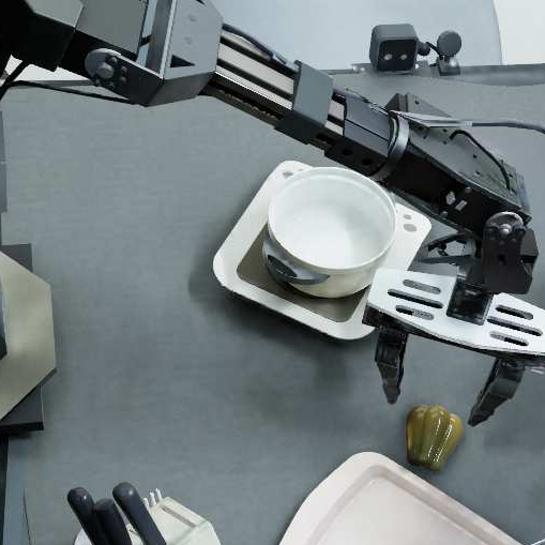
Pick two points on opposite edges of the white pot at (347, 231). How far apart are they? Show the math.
True size ≈ 12.1 cm
Edge pixels: (318, 296), (342, 168)
Size in the image = √((342 - 318)² + (296 - 168)²) = 130 px
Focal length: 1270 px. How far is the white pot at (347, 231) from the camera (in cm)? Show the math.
Distance = focal length · true size / size in the image = 1270 · 12.1 / 130 = 118.2 cm
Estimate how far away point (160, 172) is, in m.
1.24
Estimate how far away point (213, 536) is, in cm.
88.9
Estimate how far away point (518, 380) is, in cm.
99.0
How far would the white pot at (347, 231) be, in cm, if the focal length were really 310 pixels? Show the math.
Distance = focal length · true size / size in the image = 310 · 12.1 / 130 = 28.9 cm
